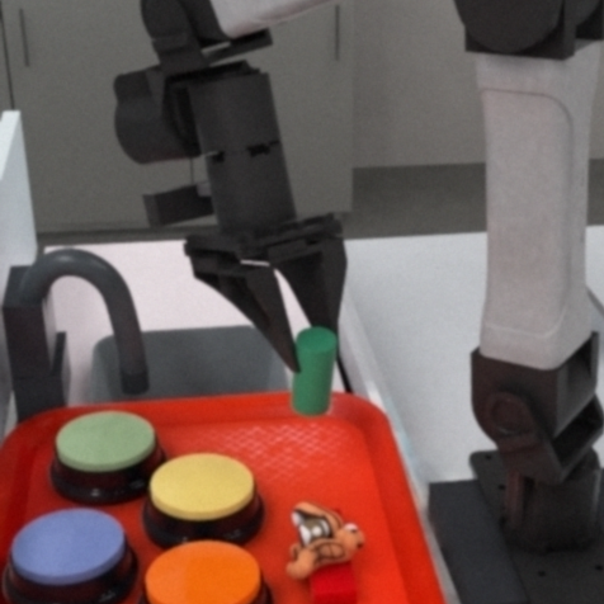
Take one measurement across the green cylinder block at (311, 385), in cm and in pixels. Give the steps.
Physical size ~ 6.6 cm
Edge pixels: (309, 417), (317, 327)
Size in pixels = sqrt((317 - 309)**2 + (417 - 327)**2) = 90 px
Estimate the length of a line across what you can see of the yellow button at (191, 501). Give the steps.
Physical size ~ 8.3 cm
Edge pixels: (143, 504), (262, 498)
Size in pixels = sqrt((262 - 143)**2 + (504 - 498)**2) = 119 px
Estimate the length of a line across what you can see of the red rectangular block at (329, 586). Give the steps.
Physical size ~ 3.0 cm
Edge pixels: (311, 590), (356, 581)
Size in pixels = sqrt((356 - 311)**2 + (590 - 581)**2) = 46 px
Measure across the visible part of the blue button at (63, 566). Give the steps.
Physical size ~ 8.4 cm
Edge pixels: (6, 566), (140, 566)
Size in pixels = 140 - 6 = 134 px
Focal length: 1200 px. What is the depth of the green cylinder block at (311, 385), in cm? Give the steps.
Depth = focal length * physical size / size in pixels = 1200 * 6.6 / 90 = 88.0 cm
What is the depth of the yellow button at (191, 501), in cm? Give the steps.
Depth = focal length * physical size / size in pixels = 1200 * 8.3 / 119 = 83.7 cm
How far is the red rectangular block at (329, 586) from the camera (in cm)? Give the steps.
Depth = focal length * physical size / size in pixels = 1200 * 3.0 / 46 = 78.3 cm
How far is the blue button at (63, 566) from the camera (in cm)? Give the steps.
Depth = focal length * physical size / size in pixels = 1200 * 8.4 / 134 = 75.2 cm
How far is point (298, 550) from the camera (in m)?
0.798
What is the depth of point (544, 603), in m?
0.772
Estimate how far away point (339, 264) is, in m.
0.843
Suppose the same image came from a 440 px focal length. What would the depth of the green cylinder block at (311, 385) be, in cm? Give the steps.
Depth = focal length * physical size / size in pixels = 440 * 6.6 / 90 = 32.3 cm
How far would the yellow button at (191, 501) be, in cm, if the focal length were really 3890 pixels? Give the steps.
Depth = focal length * physical size / size in pixels = 3890 * 8.3 / 119 = 271.3 cm
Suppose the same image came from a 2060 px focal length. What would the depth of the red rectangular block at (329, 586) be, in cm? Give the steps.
Depth = focal length * physical size / size in pixels = 2060 * 3.0 / 46 = 134.3 cm
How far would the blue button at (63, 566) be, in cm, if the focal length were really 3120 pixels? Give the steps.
Depth = focal length * physical size / size in pixels = 3120 * 8.4 / 134 = 195.6 cm
